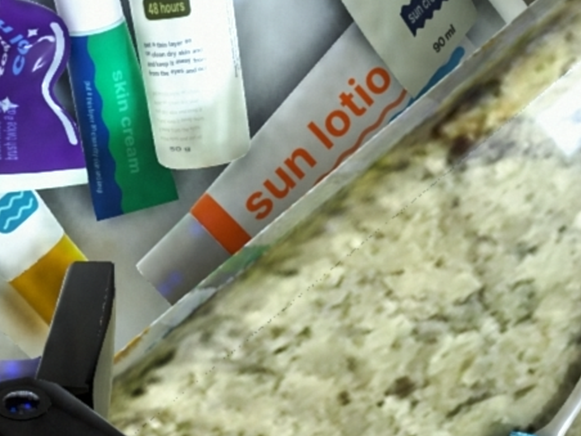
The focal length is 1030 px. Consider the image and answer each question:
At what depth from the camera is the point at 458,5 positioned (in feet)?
1.306

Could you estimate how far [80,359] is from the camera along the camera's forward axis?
124 mm

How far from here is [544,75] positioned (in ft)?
0.947

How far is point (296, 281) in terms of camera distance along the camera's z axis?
0.982 feet

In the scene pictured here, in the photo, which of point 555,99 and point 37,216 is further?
point 37,216

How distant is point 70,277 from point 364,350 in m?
0.176

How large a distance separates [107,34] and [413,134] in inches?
5.07

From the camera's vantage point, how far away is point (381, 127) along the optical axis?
0.397 metres

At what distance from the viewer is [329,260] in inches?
11.74

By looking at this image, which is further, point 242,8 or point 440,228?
point 242,8

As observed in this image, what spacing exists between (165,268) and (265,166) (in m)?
0.053

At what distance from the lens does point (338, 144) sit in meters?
0.390

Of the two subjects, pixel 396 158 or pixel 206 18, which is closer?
pixel 396 158

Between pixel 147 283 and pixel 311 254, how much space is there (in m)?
0.144

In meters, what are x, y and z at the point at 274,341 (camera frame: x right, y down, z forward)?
(-0.005, 0.036, 0.304)

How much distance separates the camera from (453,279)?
12.03 inches

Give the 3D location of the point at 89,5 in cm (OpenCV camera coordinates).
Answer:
(-7.1, -7.5, 36.0)

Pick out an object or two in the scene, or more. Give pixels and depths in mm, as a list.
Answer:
- white bottle (181,27): 356 mm
- white tube (411,26): 389 mm
